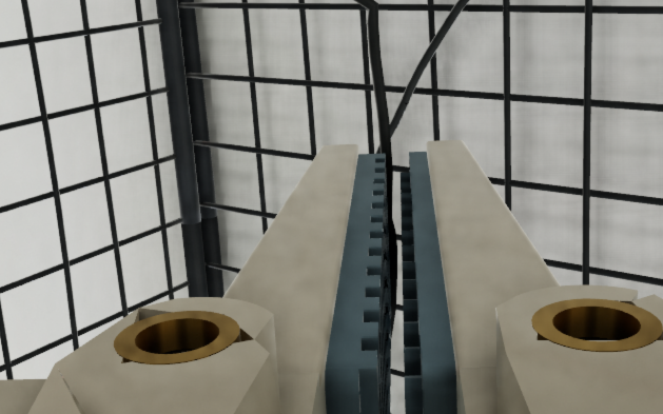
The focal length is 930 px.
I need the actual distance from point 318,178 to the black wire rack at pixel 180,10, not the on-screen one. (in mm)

Around 90 millimeters.

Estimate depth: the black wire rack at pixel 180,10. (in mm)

Around 171 millimeters.

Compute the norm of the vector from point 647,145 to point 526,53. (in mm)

Around 22 millimeters.

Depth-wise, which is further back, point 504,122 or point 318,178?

Point 504,122.

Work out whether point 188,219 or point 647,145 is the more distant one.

Point 188,219.

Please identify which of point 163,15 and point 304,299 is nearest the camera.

Point 304,299.

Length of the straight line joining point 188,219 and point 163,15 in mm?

Around 39 millimeters.

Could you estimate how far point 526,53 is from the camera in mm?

Around 138 millimeters.

